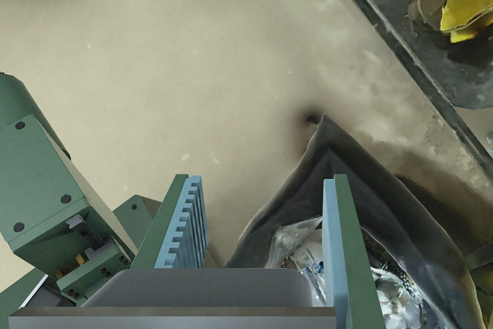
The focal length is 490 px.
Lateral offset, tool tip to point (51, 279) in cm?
Left: 14.2 cm
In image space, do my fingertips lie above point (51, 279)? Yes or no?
Yes
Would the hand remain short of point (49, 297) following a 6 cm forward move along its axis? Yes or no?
Yes
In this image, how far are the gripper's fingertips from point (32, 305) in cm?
21.9 cm
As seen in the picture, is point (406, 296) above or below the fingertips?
Below
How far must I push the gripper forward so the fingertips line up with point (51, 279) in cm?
10.7 cm
